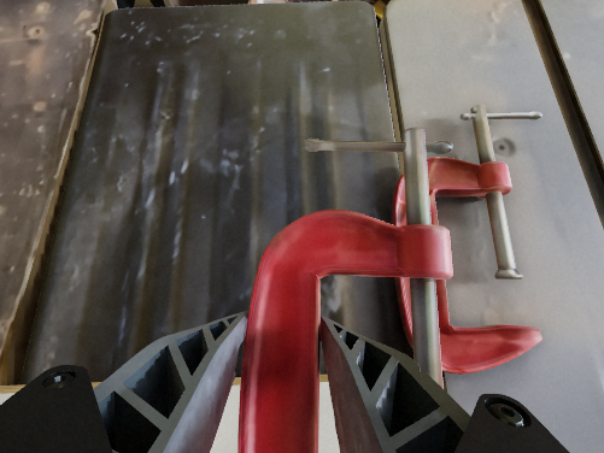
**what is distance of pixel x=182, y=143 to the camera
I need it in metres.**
The z-distance from the camera to pixel x=182, y=143 is 0.202 meters.

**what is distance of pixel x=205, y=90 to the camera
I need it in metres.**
The z-distance from the camera to pixel x=205, y=90 is 0.215 meters.

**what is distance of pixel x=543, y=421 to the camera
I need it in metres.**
The z-distance from the camera to pixel x=543, y=421 is 0.171 meters.

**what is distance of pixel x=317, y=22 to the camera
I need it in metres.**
The z-distance from the camera to pixel x=317, y=22 is 0.237 meters.

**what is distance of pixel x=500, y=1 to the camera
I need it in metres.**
The z-distance from the camera to pixel x=500, y=1 is 0.248 meters.

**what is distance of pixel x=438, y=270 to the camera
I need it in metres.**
The z-distance from the camera to pixel x=438, y=270 is 0.102 meters.

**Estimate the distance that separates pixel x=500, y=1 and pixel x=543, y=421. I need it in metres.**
The segment joining pixel x=500, y=1 and pixel x=543, y=421 has a length of 0.301 meters.

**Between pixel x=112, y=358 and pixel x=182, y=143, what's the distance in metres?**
The 3D distance between pixel x=112, y=358 and pixel x=182, y=143 comes to 0.140 meters.

